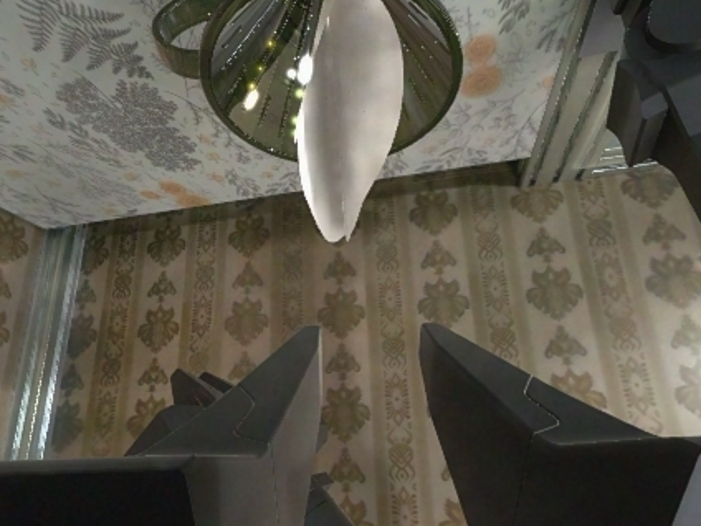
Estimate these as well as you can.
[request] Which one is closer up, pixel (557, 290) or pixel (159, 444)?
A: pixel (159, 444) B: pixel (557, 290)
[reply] A
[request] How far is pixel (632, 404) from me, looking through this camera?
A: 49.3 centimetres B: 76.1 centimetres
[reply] A
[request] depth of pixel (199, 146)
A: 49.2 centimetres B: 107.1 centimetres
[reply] A
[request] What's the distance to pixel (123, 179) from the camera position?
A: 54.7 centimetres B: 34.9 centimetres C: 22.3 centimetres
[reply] A
